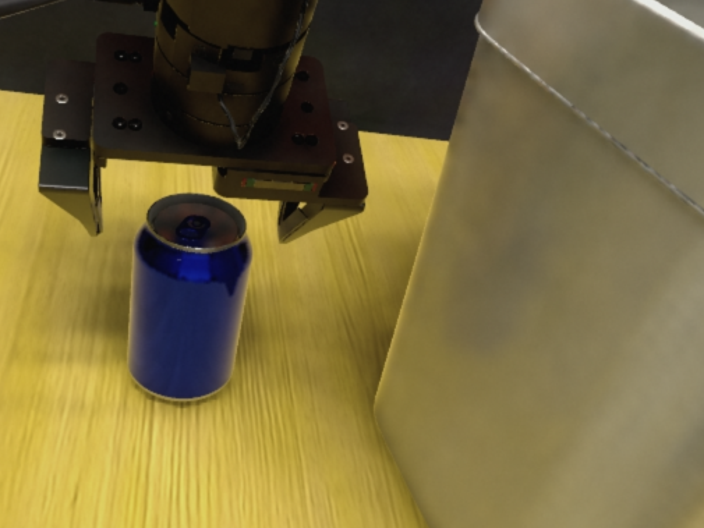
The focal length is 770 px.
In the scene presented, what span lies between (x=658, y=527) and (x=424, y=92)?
549 millimetres

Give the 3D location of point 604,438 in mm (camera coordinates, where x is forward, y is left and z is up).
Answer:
(294, -96, -66)

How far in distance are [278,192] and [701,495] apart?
0.685ft

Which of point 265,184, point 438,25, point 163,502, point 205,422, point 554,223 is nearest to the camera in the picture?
point 554,223

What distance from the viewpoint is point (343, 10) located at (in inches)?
26.94

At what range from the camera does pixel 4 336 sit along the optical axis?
1.518 feet

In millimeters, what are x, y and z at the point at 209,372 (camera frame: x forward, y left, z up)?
(437, 82, -63)

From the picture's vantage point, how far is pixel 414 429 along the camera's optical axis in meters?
0.423

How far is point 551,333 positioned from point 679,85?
0.109 m

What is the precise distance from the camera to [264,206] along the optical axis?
64.2 centimetres

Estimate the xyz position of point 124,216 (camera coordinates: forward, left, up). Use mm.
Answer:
(589, 176, 37)

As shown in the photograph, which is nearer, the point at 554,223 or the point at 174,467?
the point at 554,223

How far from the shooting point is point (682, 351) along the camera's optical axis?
260 millimetres

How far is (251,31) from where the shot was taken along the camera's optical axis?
0.267 metres

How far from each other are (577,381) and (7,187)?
0.468 metres

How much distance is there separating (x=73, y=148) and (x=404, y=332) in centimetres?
20.0

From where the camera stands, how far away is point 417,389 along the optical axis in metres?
0.417

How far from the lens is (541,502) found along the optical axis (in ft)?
1.078

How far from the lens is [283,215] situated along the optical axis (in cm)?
41.8

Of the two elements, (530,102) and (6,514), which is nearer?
(530,102)

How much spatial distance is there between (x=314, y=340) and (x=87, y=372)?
0.150 metres

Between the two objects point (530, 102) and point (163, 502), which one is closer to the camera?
point (530, 102)

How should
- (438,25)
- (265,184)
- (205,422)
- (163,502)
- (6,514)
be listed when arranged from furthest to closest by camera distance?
1. (438,25)
2. (205,422)
3. (163,502)
4. (6,514)
5. (265,184)
